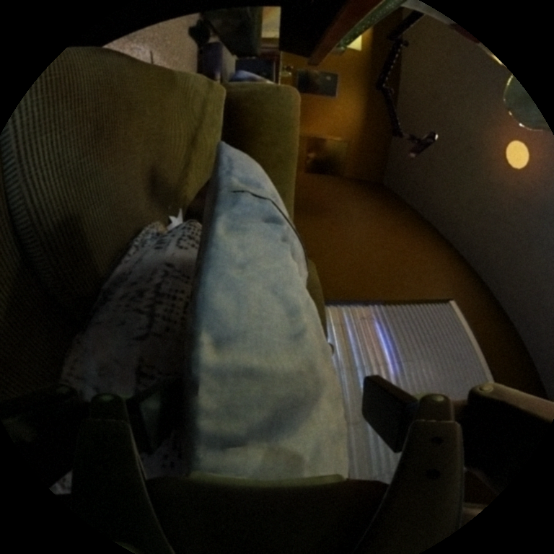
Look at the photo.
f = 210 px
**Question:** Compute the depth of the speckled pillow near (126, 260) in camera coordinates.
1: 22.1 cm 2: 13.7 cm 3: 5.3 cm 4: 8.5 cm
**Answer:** 1

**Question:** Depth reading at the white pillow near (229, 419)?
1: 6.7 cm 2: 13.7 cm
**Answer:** 1

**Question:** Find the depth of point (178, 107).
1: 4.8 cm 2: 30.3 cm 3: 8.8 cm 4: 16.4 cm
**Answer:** 2

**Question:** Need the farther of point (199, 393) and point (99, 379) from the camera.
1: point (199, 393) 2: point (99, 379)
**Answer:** 2

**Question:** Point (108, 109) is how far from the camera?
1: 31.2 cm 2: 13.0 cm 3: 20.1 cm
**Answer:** 2

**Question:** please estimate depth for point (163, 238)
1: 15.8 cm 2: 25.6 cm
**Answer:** 2

